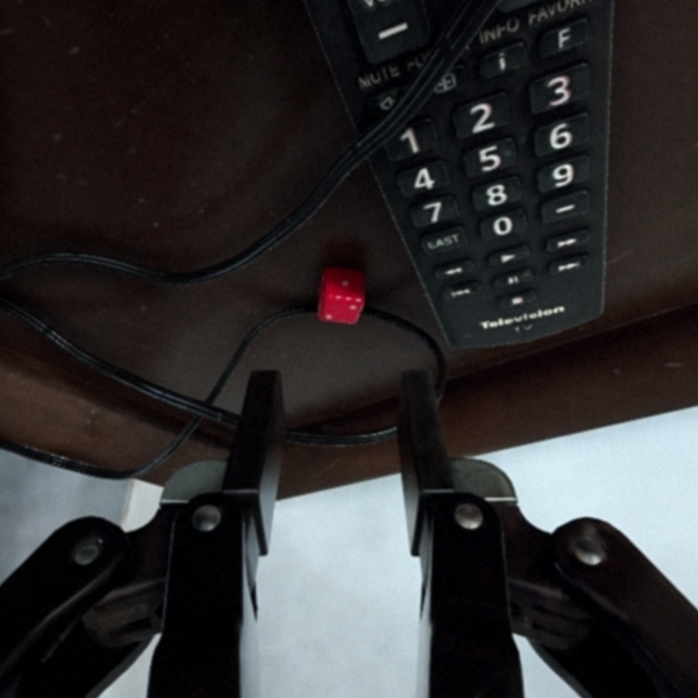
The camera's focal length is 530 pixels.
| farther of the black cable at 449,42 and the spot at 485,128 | The spot at 485,128 |
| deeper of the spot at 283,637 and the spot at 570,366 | The spot at 283,637 |
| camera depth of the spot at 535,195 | 12 cm |
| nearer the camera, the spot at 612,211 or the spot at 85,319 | The spot at 612,211 |
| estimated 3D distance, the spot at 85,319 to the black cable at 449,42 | 18 cm |
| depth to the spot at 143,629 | 9 cm |
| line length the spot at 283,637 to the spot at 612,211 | 30 cm |
